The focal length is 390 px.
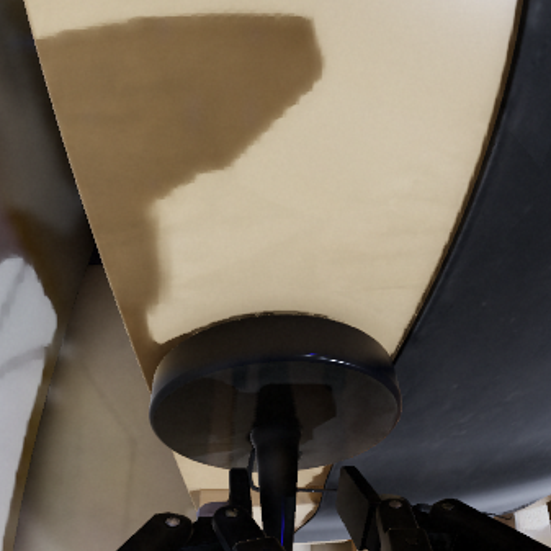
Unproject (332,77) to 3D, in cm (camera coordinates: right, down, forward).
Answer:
(1.6, -5.0, 9.1)

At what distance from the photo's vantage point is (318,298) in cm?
14.4

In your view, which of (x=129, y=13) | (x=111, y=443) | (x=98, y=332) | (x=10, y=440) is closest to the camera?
(x=129, y=13)

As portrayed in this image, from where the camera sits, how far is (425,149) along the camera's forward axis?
106mm

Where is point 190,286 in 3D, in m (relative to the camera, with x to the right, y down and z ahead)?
(-0.030, 0.004, 0.134)

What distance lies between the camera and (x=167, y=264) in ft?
0.41

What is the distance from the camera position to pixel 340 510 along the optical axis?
143 millimetres

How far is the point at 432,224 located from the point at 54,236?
799mm

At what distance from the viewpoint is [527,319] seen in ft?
0.51

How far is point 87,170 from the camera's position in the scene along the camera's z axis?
0.324ft

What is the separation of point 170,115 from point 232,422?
12.6 centimetres

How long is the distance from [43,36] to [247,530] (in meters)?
0.14

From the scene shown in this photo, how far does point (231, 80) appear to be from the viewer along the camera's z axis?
8.9cm

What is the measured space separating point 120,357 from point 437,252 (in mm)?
716

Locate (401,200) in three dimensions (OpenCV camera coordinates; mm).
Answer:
(39, -24, 117)

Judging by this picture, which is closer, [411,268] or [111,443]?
[411,268]

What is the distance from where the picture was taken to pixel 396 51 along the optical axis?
0.09 metres

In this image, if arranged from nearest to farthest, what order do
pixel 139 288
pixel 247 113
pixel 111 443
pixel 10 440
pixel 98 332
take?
pixel 247 113, pixel 139 288, pixel 10 440, pixel 111 443, pixel 98 332

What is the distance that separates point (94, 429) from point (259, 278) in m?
0.62

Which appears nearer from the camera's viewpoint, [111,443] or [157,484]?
[157,484]

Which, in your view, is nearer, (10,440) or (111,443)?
(10,440)

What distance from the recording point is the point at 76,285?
32.91 inches

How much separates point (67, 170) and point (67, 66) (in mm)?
874
